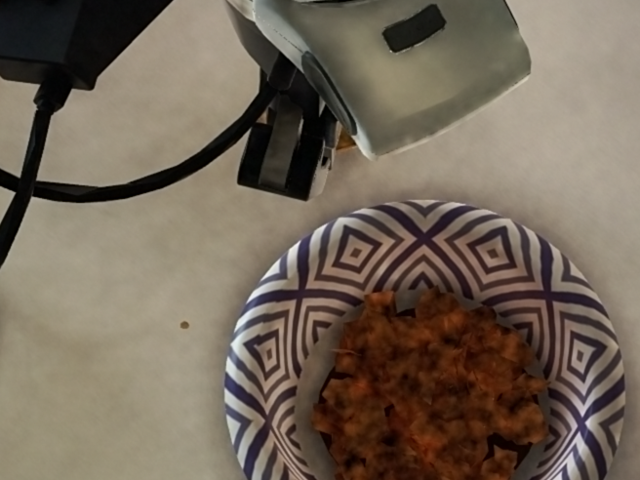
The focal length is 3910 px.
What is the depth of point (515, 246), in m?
1.467
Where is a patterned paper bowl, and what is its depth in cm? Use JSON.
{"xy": [453, 361], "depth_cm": 147.0}
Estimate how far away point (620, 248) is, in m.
1.504
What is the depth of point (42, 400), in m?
1.480
